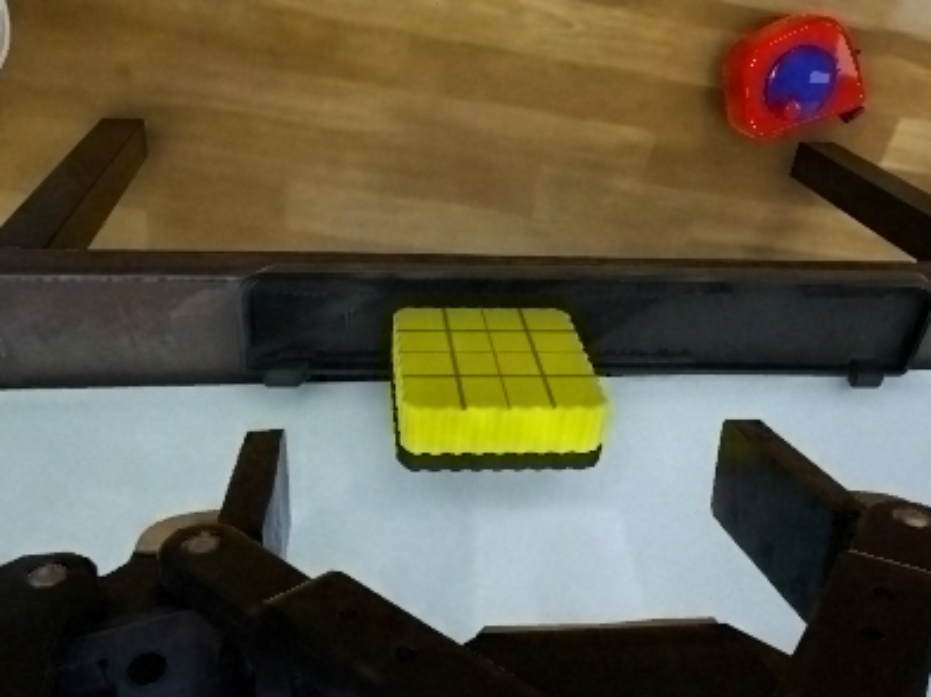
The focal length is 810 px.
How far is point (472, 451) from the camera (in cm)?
20.0
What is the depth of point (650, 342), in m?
0.25
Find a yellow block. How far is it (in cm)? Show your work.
Position in the image: (538, 366)
Edges: (390, 389), (603, 389)
Span in the image = 603 - 390 = 213 px
True span ≈ 5.6 cm
Distance = focal length · true span / span in the image = 810 · 5.6 / 213 = 21.3 cm
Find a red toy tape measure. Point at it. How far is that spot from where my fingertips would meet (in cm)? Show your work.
Where the fingertips would meet: at (494, 438), depth ≈ 17.1 cm
Red toy tape measure: at (771, 65), depth ≈ 37.7 cm
Ahead = object depth - fingertip depth = 37.7 - 17.1 = 20.6 cm
Right of the fingertips ≈ 14.8 cm
Down from the fingertips ≈ -15.2 cm
Distance = √(ahead² + right² + down²) = √(20.6² + 14.8² + (-15.2)²) = 29.6 cm
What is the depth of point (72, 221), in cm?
28.8
